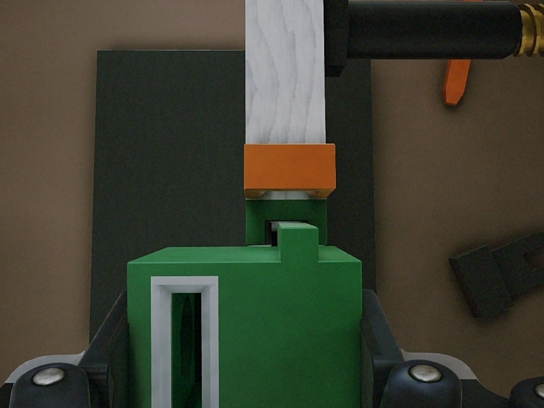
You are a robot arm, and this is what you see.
the wedge seen at (456, 70) alignment move from the gripper axis: 12.4 cm right, 5.4 cm up
the black block seen at (496, 272) left/right from fingers: 14.3 cm right
the black block seen at (496, 272) distance to camera: 35.1 cm
the wedge seen at (456, 70) distance along gripper axis: 24.7 cm
